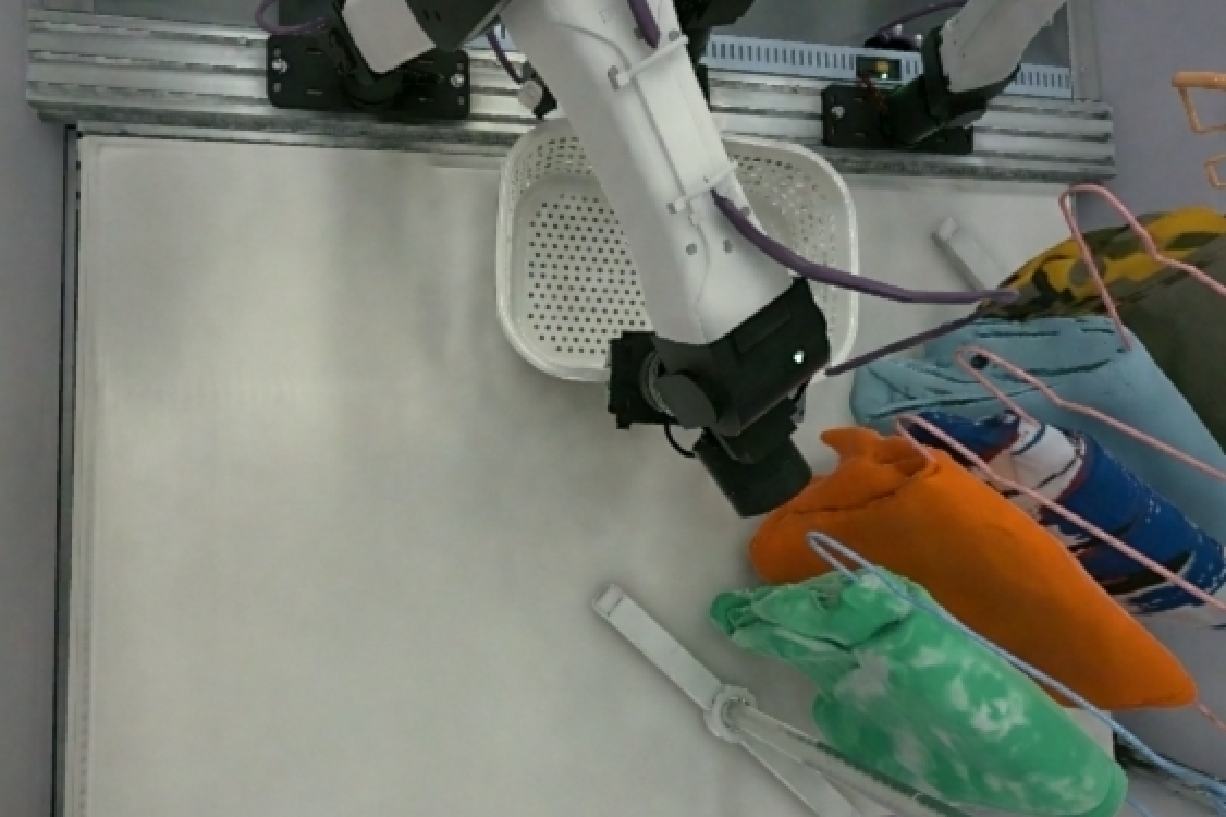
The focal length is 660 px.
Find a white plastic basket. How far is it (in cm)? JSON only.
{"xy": [565, 181], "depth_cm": 68.9}
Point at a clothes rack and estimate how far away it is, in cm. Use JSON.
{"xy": [737, 724], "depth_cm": 64.7}
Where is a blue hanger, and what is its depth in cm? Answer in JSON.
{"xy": [1209, 787], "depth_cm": 34.7}
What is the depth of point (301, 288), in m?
0.650
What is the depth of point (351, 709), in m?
0.632
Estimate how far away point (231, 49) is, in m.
0.654
